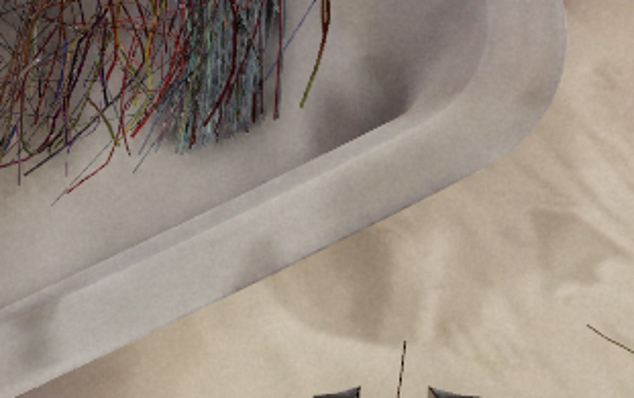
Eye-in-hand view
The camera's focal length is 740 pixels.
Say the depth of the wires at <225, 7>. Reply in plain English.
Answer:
That's 27.5 cm.
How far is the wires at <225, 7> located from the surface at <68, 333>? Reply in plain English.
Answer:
About 14.3 cm apart.
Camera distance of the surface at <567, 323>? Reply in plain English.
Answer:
Estimated at 24.9 cm.
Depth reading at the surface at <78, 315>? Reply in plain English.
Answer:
Somewhere near 17.7 cm.
